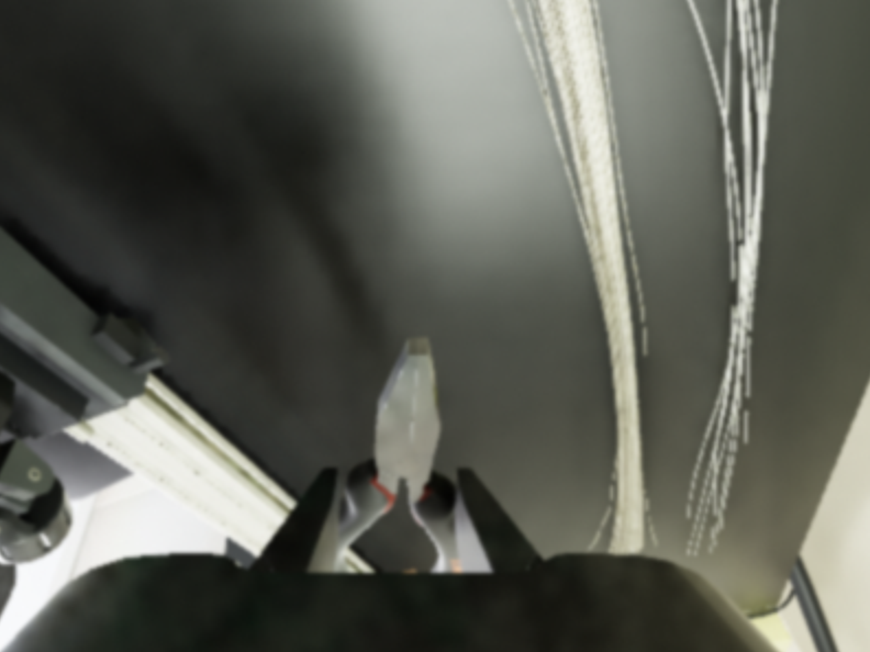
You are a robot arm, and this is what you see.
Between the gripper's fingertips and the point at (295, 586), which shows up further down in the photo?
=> the point at (295, 586)
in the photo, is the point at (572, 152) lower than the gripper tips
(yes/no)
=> no
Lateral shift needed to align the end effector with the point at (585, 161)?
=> 6.9 cm to the right
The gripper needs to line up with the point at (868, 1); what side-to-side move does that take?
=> 14.7 cm to the right
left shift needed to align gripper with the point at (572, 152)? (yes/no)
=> no
